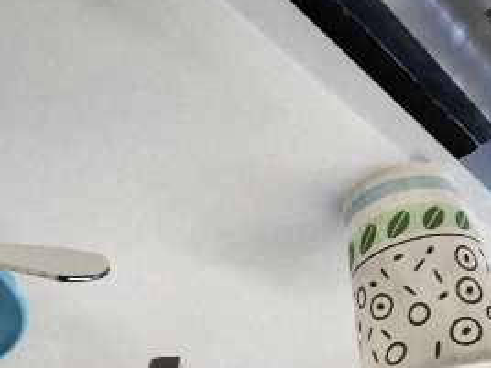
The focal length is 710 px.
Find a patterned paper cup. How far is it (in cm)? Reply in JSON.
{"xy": [425, 323], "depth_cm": 31.0}
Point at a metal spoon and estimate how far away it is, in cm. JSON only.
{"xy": [87, 268], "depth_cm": 21.6}
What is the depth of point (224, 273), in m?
0.431
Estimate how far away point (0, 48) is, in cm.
25.4
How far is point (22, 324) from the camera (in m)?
0.300
